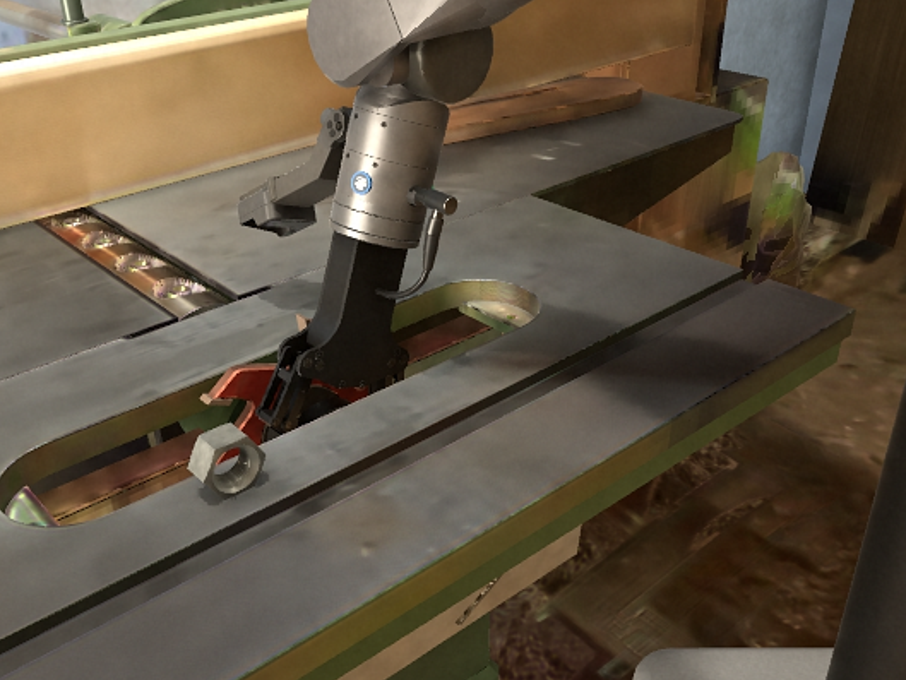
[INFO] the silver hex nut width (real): 4.1 cm.
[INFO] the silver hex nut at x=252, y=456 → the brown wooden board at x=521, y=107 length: 69.4 cm.
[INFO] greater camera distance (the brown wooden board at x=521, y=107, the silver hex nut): The brown wooden board.
